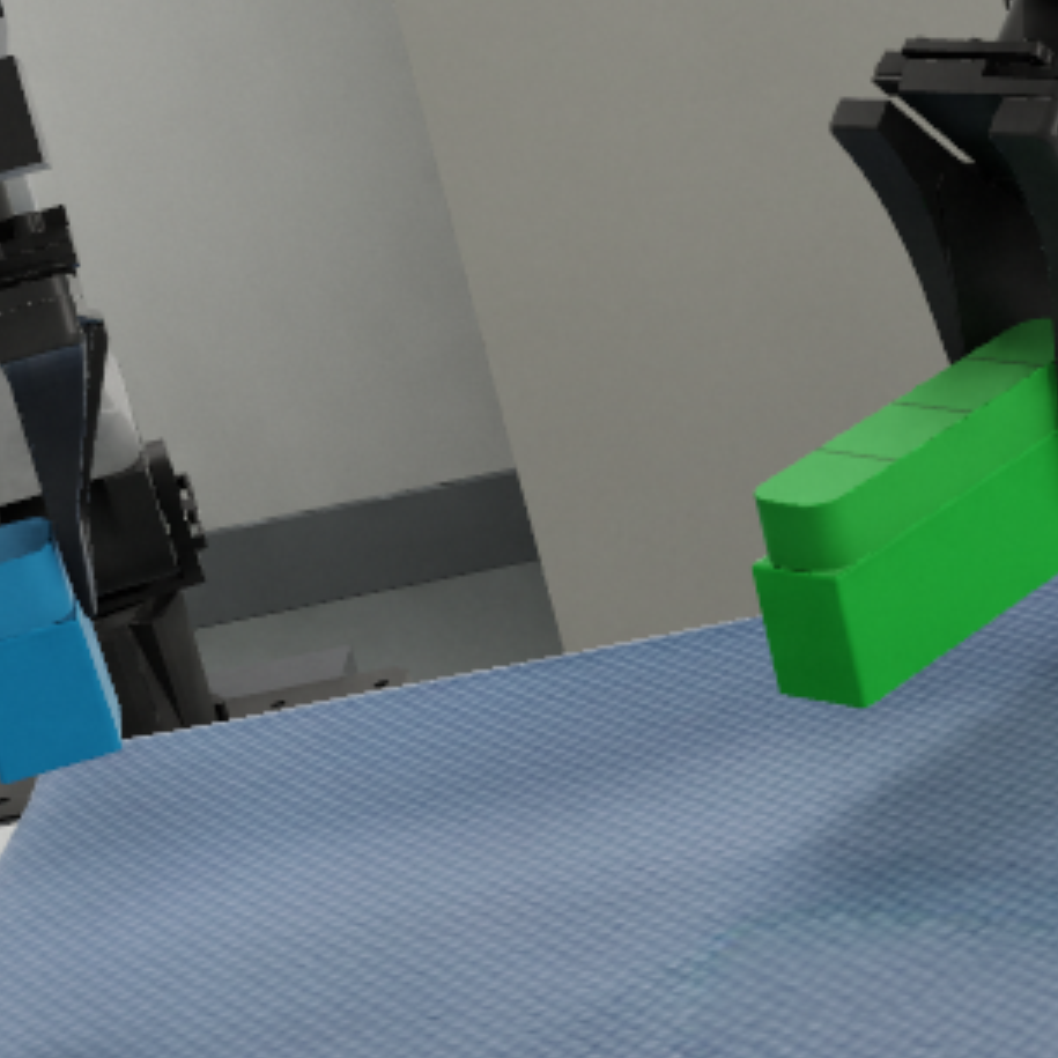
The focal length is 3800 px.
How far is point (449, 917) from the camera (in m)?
1.020
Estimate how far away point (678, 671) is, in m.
1.144
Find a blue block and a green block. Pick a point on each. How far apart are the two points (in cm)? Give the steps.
Blue block: pixel (57, 723), depth ≈ 98.4 cm
Green block: pixel (862, 594), depth ≈ 100.1 cm
Gap in the image plane ≈ 21.1 cm
Depth gap = 100.1 − 98.4 = 1.7 cm
Straight-line distance = √(gap in the image plane² + depth gap²) = √(21.1² + 1.7²) = 21.2 cm
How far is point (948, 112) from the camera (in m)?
1.047
